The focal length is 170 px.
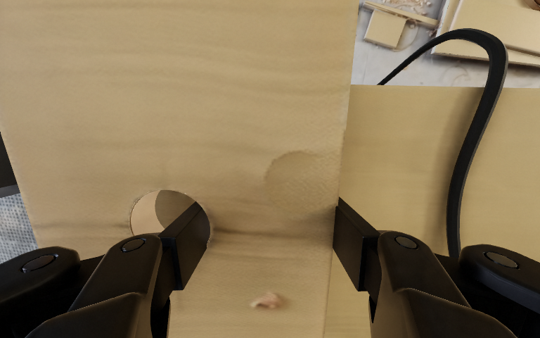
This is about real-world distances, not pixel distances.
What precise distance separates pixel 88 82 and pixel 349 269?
124 mm

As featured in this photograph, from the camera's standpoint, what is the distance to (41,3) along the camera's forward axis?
0.059 meters

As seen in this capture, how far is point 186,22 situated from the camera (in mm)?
60

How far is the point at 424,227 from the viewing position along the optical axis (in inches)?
5.44

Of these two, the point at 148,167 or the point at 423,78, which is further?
the point at 423,78

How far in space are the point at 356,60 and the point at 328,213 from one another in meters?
1.028

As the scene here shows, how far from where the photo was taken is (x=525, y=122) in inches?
4.61

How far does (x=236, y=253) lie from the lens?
8.2cm

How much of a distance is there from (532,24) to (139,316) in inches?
59.64

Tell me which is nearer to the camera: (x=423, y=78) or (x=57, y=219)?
(x=57, y=219)

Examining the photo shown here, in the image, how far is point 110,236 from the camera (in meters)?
0.079

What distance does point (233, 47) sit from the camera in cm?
6.2

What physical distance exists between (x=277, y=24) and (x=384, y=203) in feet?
0.461

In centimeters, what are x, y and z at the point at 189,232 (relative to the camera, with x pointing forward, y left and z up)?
(6.4, 3.1, -2.4)

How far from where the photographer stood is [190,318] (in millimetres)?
90

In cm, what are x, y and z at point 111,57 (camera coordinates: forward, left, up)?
(6.3, 6.0, 4.2)
